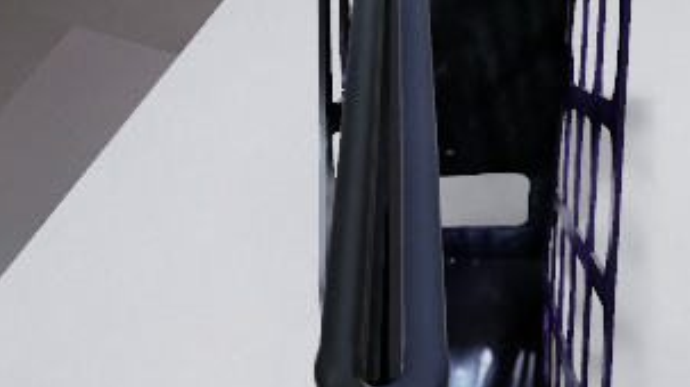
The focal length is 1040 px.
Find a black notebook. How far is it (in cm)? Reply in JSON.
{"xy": [374, 231], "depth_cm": 10.5}
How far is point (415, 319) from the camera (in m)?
0.086
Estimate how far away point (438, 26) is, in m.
0.367
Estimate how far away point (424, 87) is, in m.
0.112
